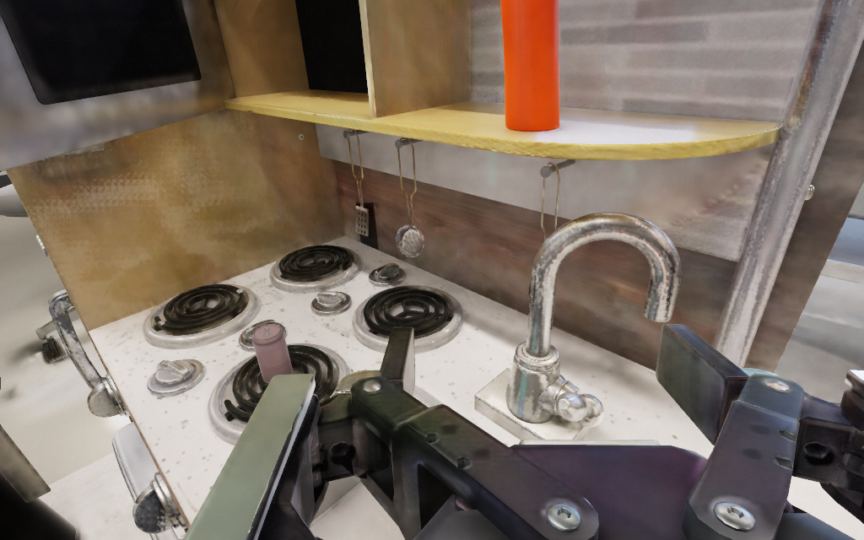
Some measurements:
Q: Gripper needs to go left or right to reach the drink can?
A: left
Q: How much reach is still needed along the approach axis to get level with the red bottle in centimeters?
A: 14.1 centimetres
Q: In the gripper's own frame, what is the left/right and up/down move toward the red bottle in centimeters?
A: 1.8 centimetres to the right, 12.0 centimetres up
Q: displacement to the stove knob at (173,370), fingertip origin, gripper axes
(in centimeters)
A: 30.8 centimetres to the left, 16.0 centimetres down, 22.8 centimetres forward
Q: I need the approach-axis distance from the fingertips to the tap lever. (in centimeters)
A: 10.7 centimetres
